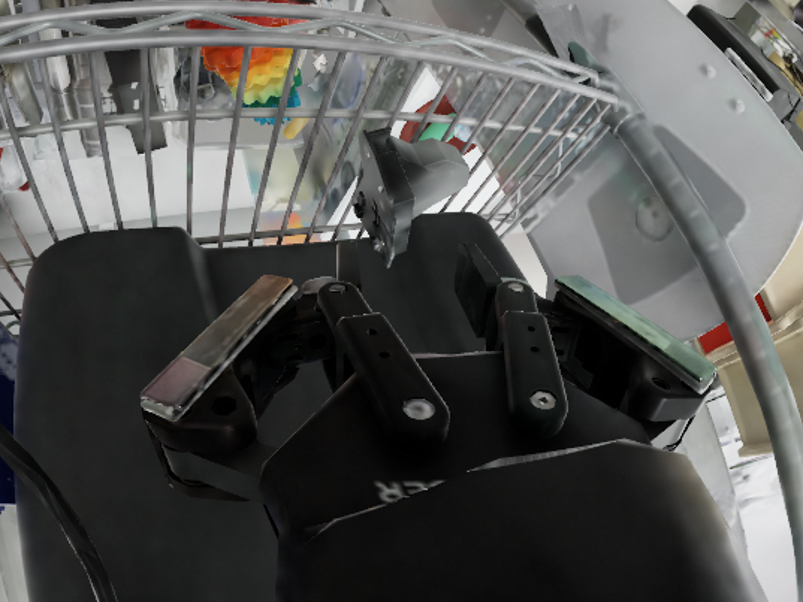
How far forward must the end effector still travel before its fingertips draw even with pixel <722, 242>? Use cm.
around 2.8 cm
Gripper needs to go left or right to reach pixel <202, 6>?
left
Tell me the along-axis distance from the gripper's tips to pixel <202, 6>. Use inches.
around 0.6 in
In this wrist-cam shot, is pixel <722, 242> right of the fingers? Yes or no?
yes
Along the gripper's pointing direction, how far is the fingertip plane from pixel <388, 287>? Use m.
around 0.085 m
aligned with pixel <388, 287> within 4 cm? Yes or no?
no
